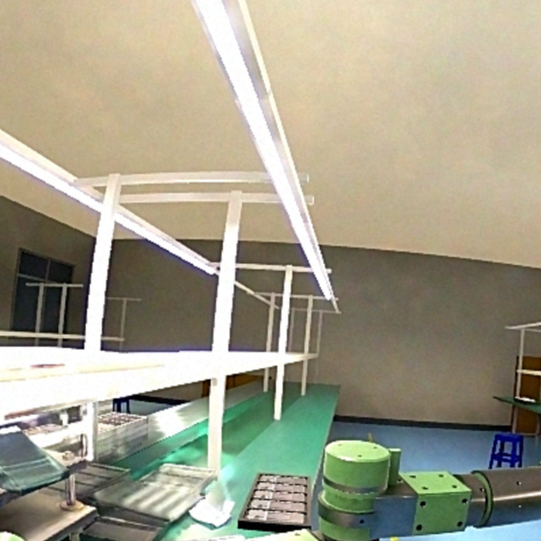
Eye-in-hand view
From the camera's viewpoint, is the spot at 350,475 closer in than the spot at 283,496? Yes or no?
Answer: Yes
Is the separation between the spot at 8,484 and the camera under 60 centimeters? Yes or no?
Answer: Yes
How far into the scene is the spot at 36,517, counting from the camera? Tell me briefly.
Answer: 42.4 centimeters.
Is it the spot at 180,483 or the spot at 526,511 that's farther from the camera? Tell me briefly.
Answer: The spot at 180,483 is further.
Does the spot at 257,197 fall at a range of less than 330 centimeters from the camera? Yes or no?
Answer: Yes
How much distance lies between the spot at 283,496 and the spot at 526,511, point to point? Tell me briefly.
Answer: I get 106.8 centimeters.
